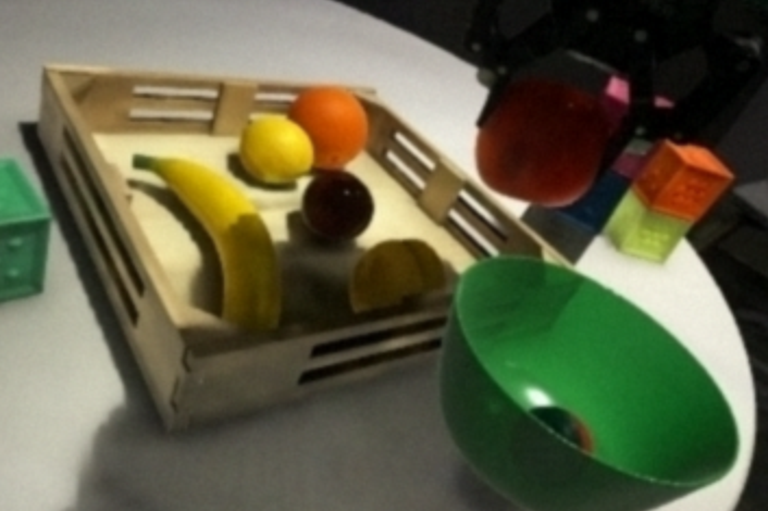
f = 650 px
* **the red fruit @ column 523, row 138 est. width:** 68 mm
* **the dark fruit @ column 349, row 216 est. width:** 52 mm
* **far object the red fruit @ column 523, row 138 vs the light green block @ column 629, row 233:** the light green block
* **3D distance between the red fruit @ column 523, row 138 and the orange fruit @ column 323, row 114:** 196 mm
